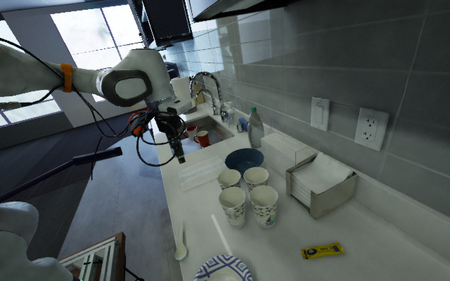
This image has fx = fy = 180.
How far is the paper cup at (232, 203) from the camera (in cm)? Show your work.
Actual size ≈ 12.9 cm
Edges: (232, 186), (232, 226)
Size in pixels = 226 − 186 = 40 px
Distance from the camera = focal length × actual size ÷ size in pixels = 180 × 12.9 ÷ 40 = 58.0 cm
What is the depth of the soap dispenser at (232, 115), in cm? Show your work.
Actual size ≈ 18.3 cm
Edges: (230, 101), (234, 128)
Size in pixels = √((234 − 230)² + (128 − 101)²) = 27 px
Distance from the camera = focal length × actual size ÷ size in pixels = 180 × 18.3 ÷ 27 = 122.0 cm
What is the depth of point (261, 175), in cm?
68.6
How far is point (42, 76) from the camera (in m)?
0.415
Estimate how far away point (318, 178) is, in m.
0.620
